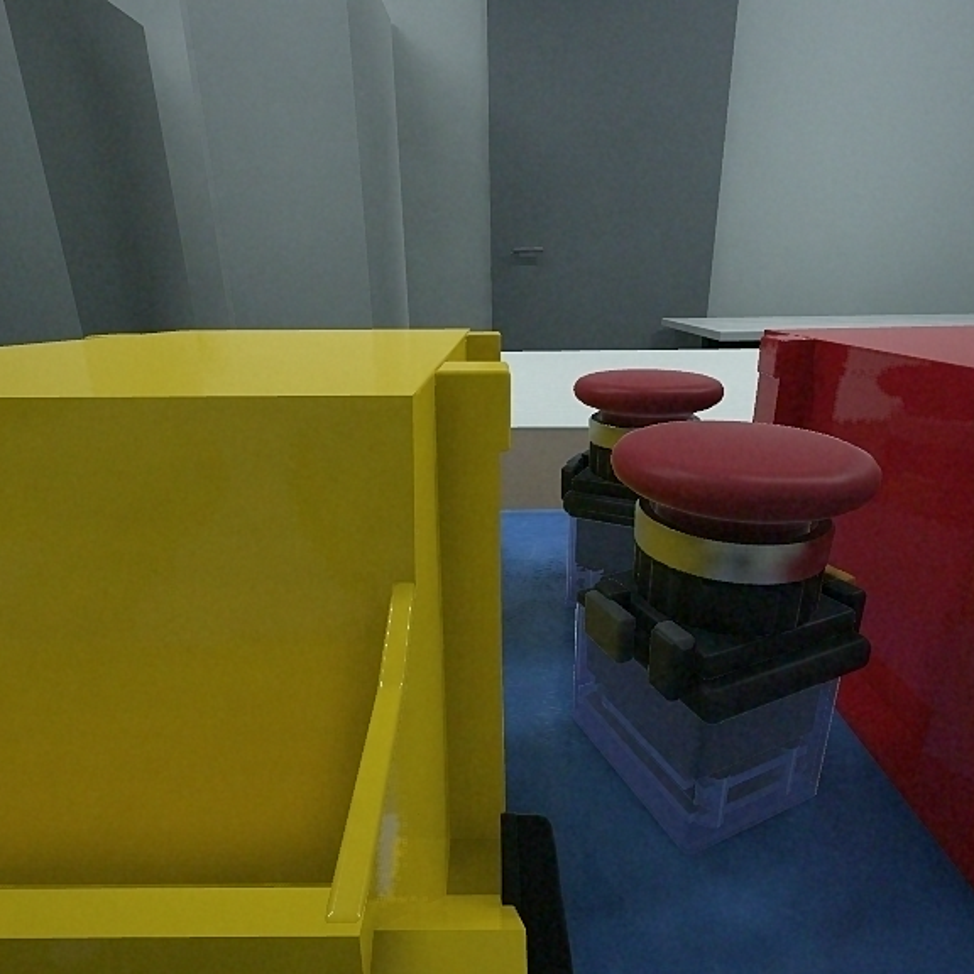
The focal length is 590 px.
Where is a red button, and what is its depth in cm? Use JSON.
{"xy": [756, 643], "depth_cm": 8.8}
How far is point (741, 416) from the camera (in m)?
0.56
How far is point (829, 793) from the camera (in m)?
0.11
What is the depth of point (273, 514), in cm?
5.3
